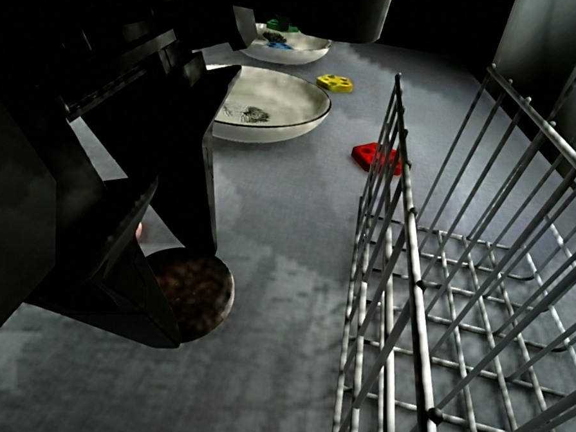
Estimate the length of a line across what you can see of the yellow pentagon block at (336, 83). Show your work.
True size ~ 5.3 cm
Edges: (316, 80), (352, 87)
Apparent size = sqrt((352 - 316)**2 + (87 - 80)**2) = 37 px
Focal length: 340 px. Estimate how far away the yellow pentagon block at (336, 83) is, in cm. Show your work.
Distance from the camera = focal length * true size / apparent size = 340 * 5.3 / 37 = 48.7 cm
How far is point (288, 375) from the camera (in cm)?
16.3
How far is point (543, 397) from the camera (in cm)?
16.9
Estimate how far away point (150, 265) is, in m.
0.146
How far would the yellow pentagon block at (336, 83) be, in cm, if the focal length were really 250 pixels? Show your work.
Distance from the camera = focal length * true size / apparent size = 250 * 5.3 / 37 = 35.8 cm
